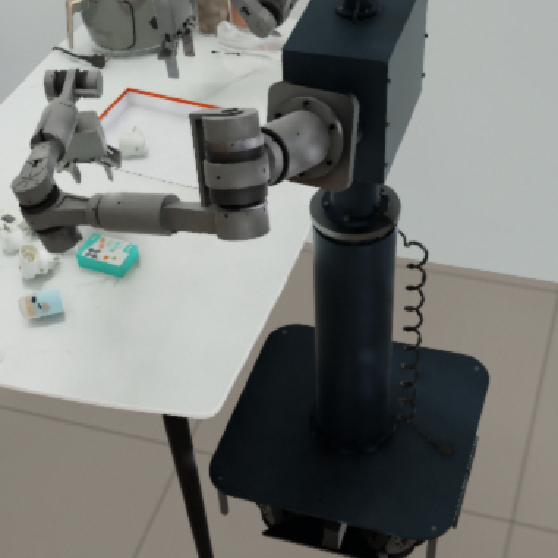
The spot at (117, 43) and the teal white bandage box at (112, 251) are 0.75 meters apart.
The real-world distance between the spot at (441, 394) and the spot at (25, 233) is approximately 0.97 meters.
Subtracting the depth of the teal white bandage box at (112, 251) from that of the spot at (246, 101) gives 0.41 meters.
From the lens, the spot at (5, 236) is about 2.02 meters away.
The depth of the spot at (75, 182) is 2.20 meters.
